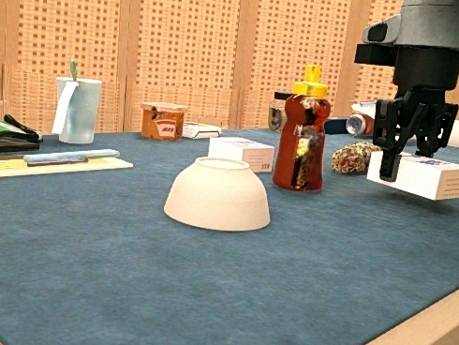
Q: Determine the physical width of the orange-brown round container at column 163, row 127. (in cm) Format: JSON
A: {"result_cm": 5.3}
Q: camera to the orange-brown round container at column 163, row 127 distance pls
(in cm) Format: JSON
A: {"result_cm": 100.6}
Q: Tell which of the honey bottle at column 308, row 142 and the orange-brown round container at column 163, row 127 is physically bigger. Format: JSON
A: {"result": "honey bottle"}
